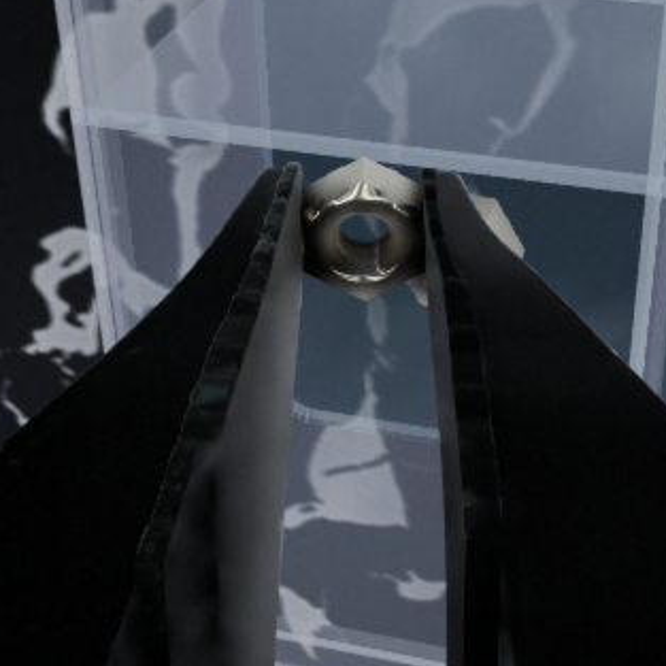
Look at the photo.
For this photo, is the small nut at (320, 201) or the spot at pixel (569, 605) closer to the camera? Reply in plain English.
Comparing the small nut at (320, 201) with the spot at pixel (569, 605), the nearer to the camera is the spot at pixel (569, 605).
Figure out whether the spot at pixel (7, 398) or the spot at pixel (96, 530) is nearer the camera. Reply in plain English.
Comparing how far the spot at pixel (96, 530) and the spot at pixel (7, 398) are from the camera, the nearer is the spot at pixel (96, 530).
please estimate depth for the spot at pixel (630, 530)
Use millimetres. Reply in plain English.
From where the picture was taken, the spot at pixel (630, 530) is about 91 mm away.
Find the distance between the spot at pixel (535, 284) and the camera. Use millimetres. Reply in plain English.
The distance from the camera to the spot at pixel (535, 284) is 120 mm.
How far off is the spot at pixel (275, 450) from whoever took this picture, in millimetres? Reply in plain English.
The distance between the camera and the spot at pixel (275, 450) comes out to 135 mm.
If you measured straight from the spot at pixel (535, 284) to the small nut at (320, 201) with a ruler, what would you get, in millimetres? Reply in plain English.
Measured point to point, the spot at pixel (535, 284) and the small nut at (320, 201) are 30 mm apart.
From this vantage point, how far off is the spot at pixel (235, 324), in millimetres? Reply in plain English.
The z-distance from the camera to the spot at pixel (235, 324) is 116 mm.
